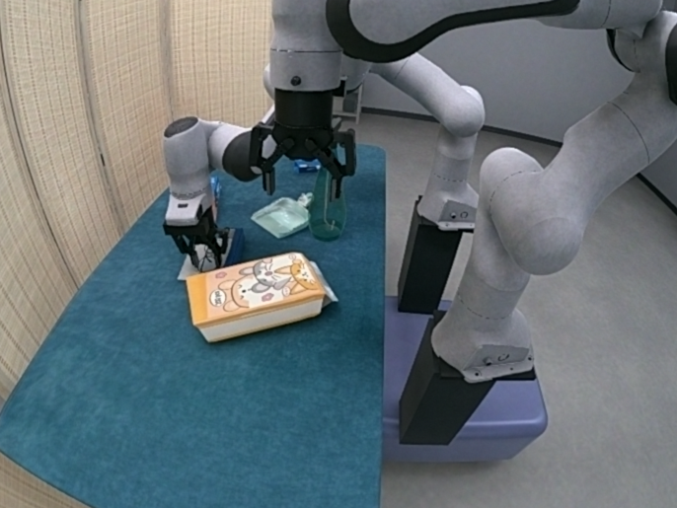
What depth does the camera see the light green dustpan seen at (275, 218) at? Tell me briefly.
About 0.997 meters.
If you stretched a string from the light green dustpan seen at (275, 218) straight to the spot at (351, 221), how long would it be? Tell me briefly.
Straight line: 0.214 meters.
What's the depth to the spot at (118, 228)? Tell me briefly.
Depth: 1.248 meters.
The spot at (200, 6) closer than 0.8 meters to the lens? Reply YES or NO.
NO
How far apart are the spot at (264, 289) and the spot at (118, 228) in real space, point to point? Tell me briefly.
Roughly 0.943 meters in a straight line.
